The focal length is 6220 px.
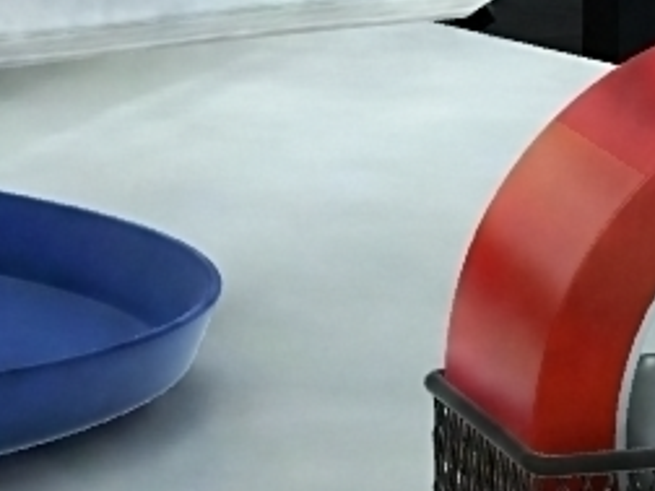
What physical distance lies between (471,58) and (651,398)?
2.022 ft

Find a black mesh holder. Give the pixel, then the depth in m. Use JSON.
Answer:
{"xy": [513, 479], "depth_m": 0.892}

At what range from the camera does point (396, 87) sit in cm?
151.7

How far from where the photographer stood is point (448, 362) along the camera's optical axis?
0.93m

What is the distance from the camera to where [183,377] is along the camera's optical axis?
120.7 cm

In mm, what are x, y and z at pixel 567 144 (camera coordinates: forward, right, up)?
(912, 35, 15)

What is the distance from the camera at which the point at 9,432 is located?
112.4cm

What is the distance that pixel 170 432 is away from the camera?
1162 mm

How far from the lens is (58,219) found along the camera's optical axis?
1.28 metres

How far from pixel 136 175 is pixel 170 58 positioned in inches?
5.98

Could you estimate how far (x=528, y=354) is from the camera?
0.89 meters

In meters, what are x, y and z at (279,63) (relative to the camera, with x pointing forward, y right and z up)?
(1.550, -0.012, 0.045)

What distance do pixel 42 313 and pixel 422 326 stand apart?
0.08m

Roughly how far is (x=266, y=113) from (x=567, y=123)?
1.864ft

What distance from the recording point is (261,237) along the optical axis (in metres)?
1.34
